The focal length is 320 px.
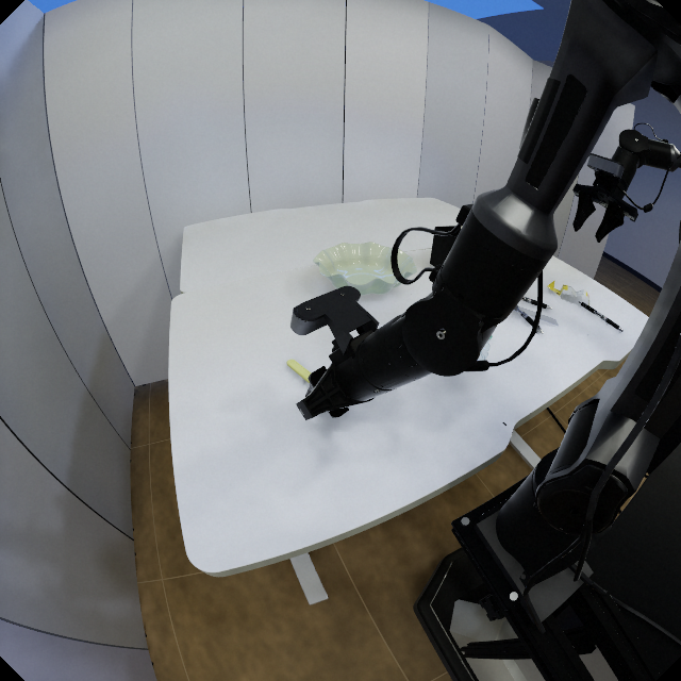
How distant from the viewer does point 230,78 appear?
33.01 inches

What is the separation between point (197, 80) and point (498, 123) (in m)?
1.556

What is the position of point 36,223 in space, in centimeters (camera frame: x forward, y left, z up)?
(63.2, 95.4, 36.6)

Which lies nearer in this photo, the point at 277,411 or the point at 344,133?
the point at 277,411

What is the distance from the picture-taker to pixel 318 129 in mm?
1096

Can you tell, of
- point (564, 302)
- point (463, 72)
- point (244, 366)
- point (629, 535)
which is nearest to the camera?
point (629, 535)

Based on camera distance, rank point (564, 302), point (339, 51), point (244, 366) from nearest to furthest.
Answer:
point (244, 366), point (564, 302), point (339, 51)

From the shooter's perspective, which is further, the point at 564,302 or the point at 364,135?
the point at 364,135

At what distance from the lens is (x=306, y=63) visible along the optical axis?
0.904m

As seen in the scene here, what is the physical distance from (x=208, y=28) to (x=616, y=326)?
5.167ft

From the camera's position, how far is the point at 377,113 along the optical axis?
1.131 metres

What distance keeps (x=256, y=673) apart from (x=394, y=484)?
859mm

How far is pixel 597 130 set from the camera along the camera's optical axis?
0.306 ft

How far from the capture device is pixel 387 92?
1081 mm

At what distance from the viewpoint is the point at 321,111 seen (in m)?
1.053

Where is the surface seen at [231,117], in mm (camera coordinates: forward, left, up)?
(936, 403, 825)

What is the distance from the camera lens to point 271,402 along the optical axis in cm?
42.4

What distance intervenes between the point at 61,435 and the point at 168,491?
0.502 meters

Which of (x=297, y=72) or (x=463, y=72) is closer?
(x=297, y=72)

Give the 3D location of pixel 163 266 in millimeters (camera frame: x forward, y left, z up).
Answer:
(1151, 727, 303)

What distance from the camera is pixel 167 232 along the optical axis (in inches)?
42.68

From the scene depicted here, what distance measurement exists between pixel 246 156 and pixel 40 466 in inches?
47.68

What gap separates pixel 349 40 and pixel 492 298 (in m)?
1.386
